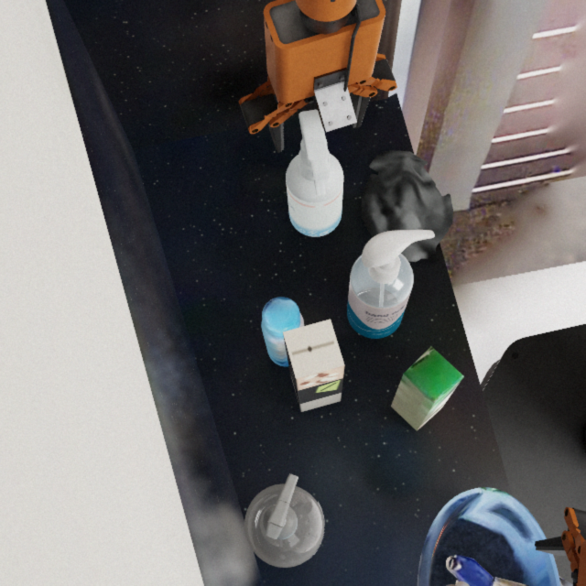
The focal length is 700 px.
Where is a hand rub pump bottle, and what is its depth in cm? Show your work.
Pixel: (385, 309)
Edge pixels: (348, 292), (409, 298)
Apparent size = √((409 - 348)² + (298 - 292)²) = 61 px
Real size ≈ 6.5 cm
Depth = focal length · real size / apparent size = 700 · 6.5 / 61 = 74.6 cm
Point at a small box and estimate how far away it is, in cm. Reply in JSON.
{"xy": [320, 356], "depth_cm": 65.1}
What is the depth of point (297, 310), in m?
0.700
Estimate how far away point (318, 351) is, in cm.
65.3
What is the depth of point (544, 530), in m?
1.214
